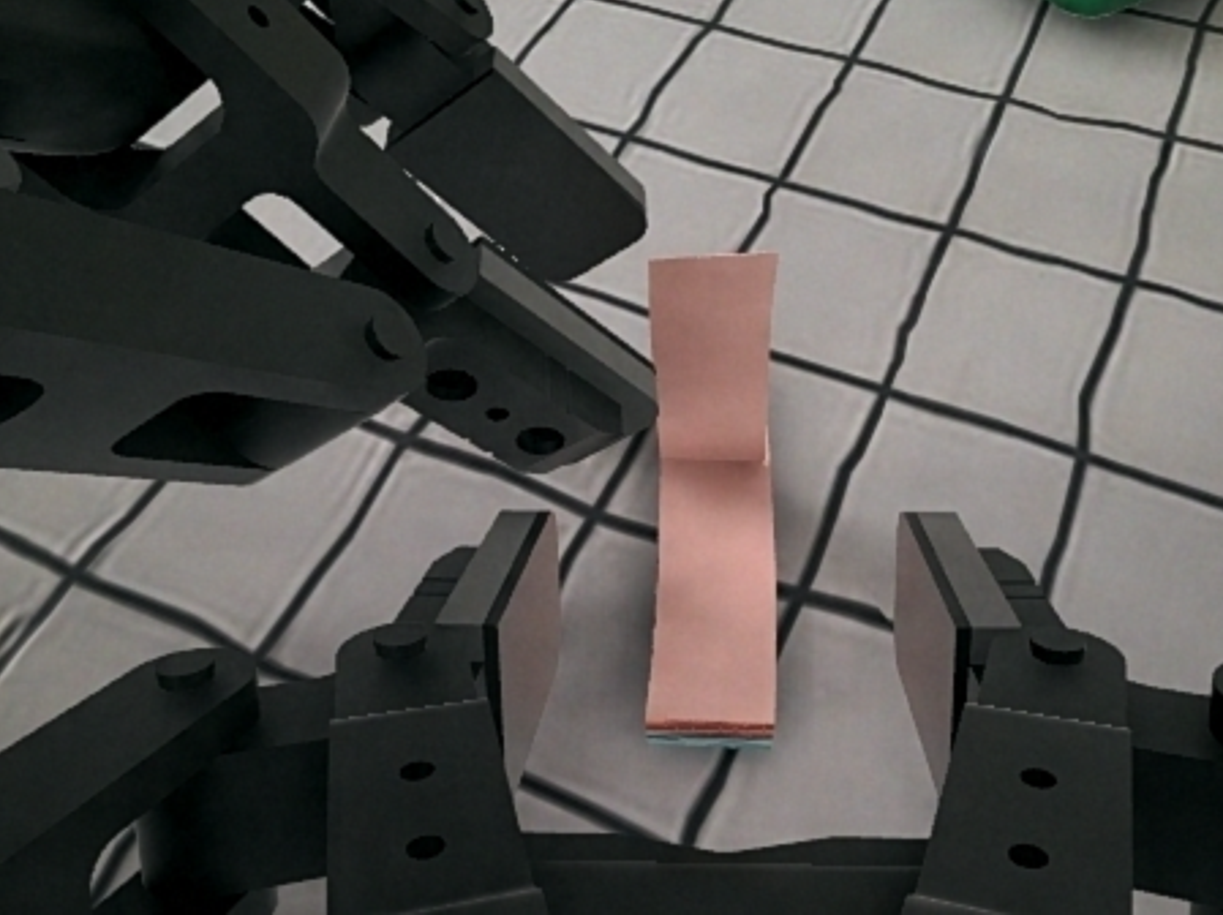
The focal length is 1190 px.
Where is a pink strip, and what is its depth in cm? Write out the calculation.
Pixel: (715, 537)
Endpoints: (657, 588), (776, 588)
Apparent size = 776 - 657 = 119 px
Actual size ≈ 1.9 cm
Depth = focal length · actual size / apparent size = 1190 · 1.9 / 119 = 19.0 cm
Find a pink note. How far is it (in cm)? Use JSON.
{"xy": [715, 412], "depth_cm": 20.1}
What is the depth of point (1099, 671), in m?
0.106
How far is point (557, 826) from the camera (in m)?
0.176
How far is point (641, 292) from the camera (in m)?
0.244
